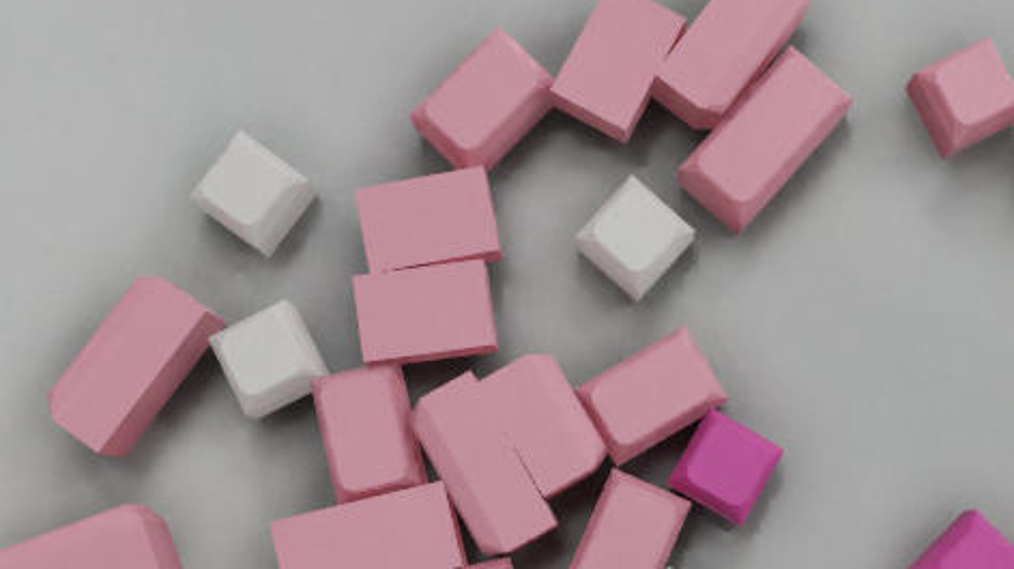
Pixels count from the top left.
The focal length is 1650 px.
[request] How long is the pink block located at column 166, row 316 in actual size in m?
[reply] 0.017
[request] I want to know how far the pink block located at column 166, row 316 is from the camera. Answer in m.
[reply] 0.153
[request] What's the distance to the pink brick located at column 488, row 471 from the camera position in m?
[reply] 0.152
